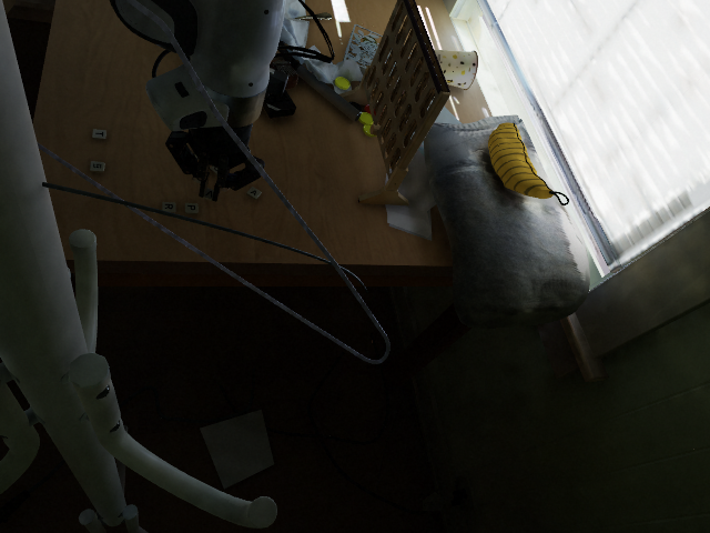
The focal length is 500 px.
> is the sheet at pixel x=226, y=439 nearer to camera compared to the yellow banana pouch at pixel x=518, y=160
no
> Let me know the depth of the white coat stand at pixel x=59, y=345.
236 mm
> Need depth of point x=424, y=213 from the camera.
919 mm
